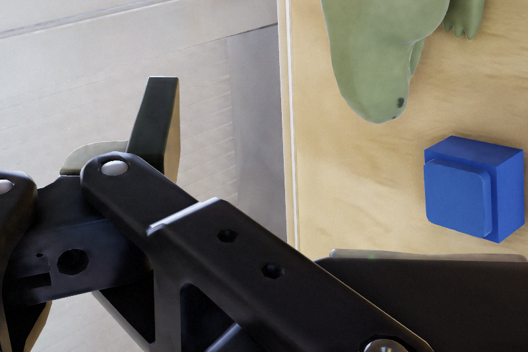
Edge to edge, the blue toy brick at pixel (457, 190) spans 3.8 centimeters.
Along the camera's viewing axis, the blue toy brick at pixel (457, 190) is 25.7 centimeters out.
